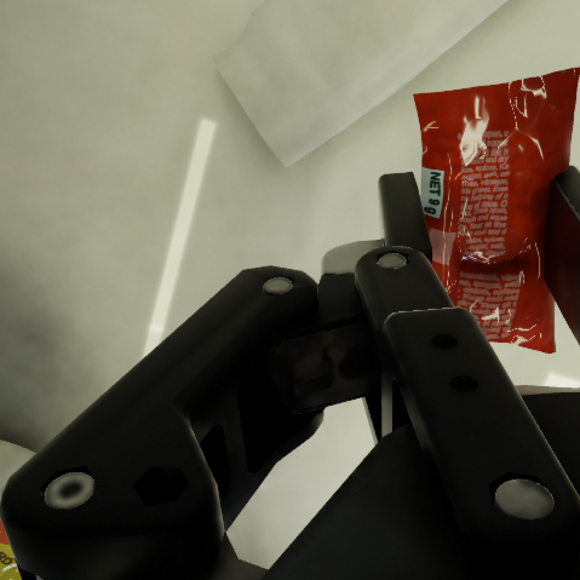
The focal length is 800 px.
Which one is more in the foreground, the spot at pixel <560, 80> or the spot at pixel <21, 492>?
The spot at pixel <21, 492> is the nearer one.

Which is the more distant of the spot at pixel <120, 280> and the spot at pixel <447, 535>?
It would be the spot at pixel <120, 280>.

If you measured straight from the spot at pixel <409, 534> to the spot at pixel <472, 522> with a ruler, what would you get?
That's roughly 1.0cm.

Report the point-to-point distance between the spot at pixel <103, 572> and the spot at pixel <21, 492>.
roughly 1.3cm

How far is the spot at pixel <103, 572> from me, looking through this camera?
Looks like 8.5cm.

